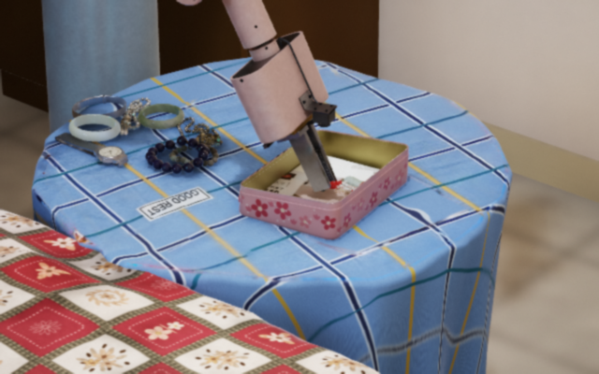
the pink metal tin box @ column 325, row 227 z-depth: 2.85 m.
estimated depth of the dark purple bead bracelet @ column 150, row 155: 3.05 m.
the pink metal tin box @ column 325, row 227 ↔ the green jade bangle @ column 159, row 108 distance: 0.44 m.
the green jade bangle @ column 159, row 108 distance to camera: 3.19 m.
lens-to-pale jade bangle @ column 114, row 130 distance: 3.12 m.
